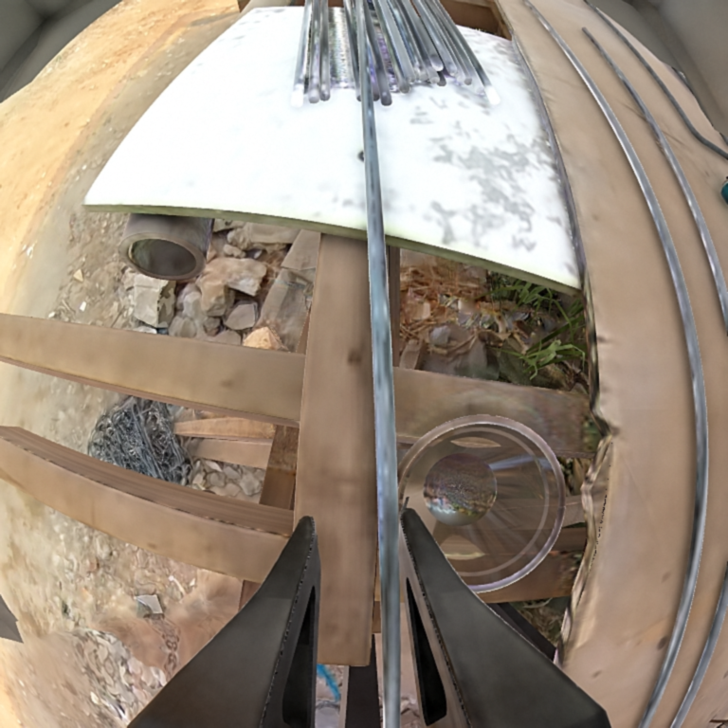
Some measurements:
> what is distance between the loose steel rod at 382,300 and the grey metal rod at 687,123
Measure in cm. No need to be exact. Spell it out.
thirty-eight centimetres
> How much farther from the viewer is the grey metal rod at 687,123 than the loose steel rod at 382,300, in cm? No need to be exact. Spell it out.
six centimetres
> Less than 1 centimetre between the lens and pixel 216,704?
nope
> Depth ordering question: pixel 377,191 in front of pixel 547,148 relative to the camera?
yep
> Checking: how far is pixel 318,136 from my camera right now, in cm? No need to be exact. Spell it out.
sixteen centimetres
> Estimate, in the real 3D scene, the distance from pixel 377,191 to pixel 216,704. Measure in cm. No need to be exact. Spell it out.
seventeen centimetres
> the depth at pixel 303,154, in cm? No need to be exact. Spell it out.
sixteen centimetres
